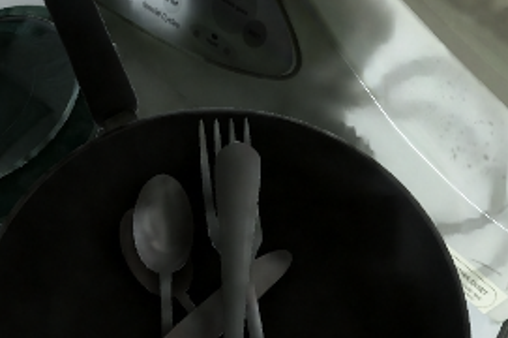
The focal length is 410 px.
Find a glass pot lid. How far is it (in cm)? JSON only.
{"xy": [6, 76], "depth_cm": 29.6}
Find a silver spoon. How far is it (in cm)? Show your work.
Position in the image: (150, 231)
Edge pixels: (141, 257), (189, 257)
Apparent size = 189 - 141 = 48 px
Actual size ~ 2.3 cm
Depth = focal length * actual size / apparent size = 410 * 2.3 / 48 = 19.6 cm
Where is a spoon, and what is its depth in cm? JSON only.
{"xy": [149, 276], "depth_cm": 18.5}
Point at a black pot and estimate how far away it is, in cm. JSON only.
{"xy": [70, 19], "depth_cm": 21.1}
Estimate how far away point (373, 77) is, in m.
0.25
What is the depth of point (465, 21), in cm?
45.7
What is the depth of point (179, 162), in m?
0.20
